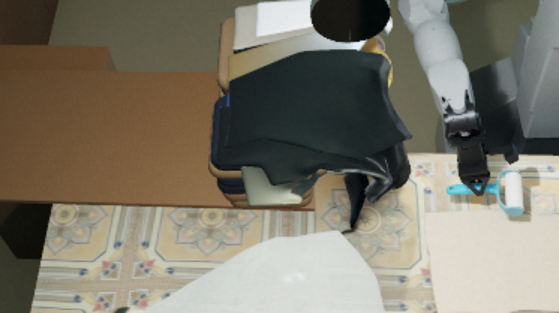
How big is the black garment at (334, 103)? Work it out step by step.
Actual size ≈ 36.6 cm
Edges: (229, 98), (393, 106)
Size in pixels = √((393 − 229)² + (106 − 98)²) = 164 px
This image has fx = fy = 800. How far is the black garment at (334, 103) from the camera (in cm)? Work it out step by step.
Depth = focal length × actual size / size in pixels = 800 × 36.6 / 164 = 178.5 cm
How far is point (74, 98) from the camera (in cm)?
222.4
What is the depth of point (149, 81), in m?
2.24
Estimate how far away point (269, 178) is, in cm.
163.5
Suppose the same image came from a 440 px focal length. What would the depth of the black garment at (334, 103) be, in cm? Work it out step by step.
Depth = focal length × actual size / size in pixels = 440 × 36.6 / 164 = 98.2 cm
